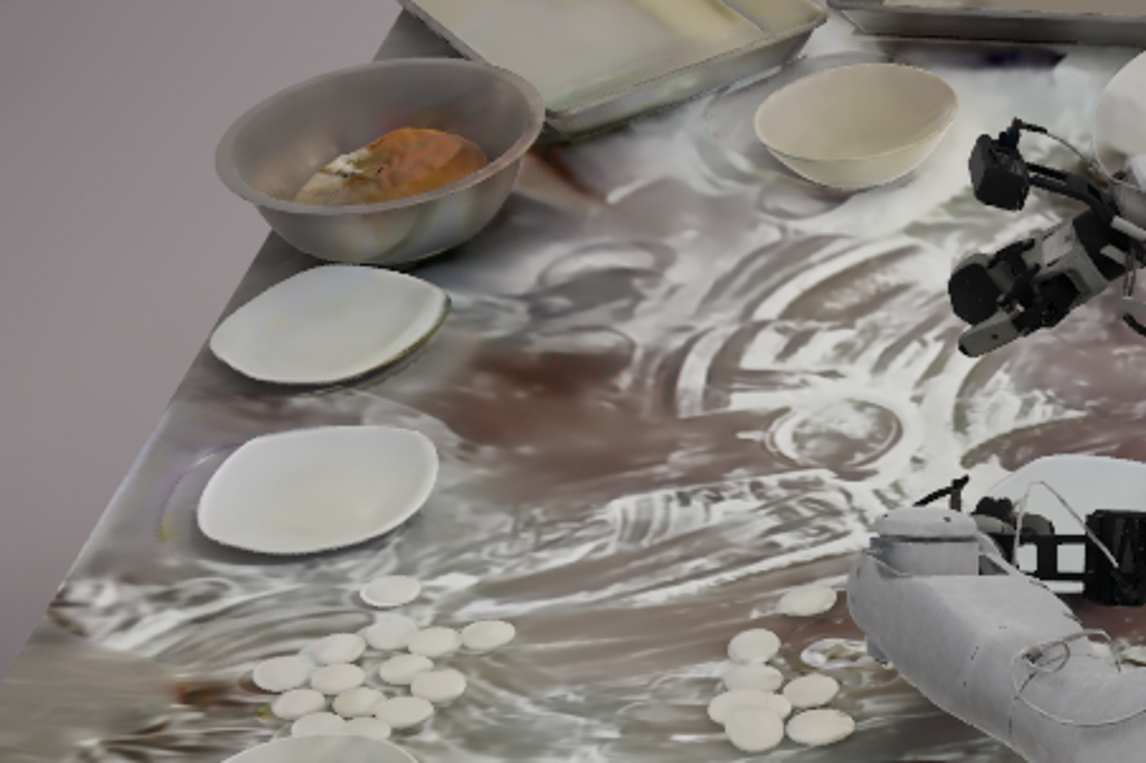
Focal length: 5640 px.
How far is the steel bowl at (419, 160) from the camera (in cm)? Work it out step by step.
Physical size ≈ 27.3 cm
Edges: (216, 160), (521, 160)
Size in the image = 521 - 216 = 305 px
Distance from the camera = focal length * physical size / size in the image = 5640 * 27.3 / 305 = 504.8 cm
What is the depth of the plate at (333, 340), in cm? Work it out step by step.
Physical size ≈ 20.2 cm
Edges: (210, 341), (451, 307)
Size in the image = sqrt((451 - 210)^2 + (341 - 307)^2) = 243 px
Distance from the camera = focal length * physical size / size in the image = 5640 * 20.2 / 243 = 468.8 cm
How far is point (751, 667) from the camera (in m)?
4.164
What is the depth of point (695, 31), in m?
5.131
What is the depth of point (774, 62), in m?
5.042
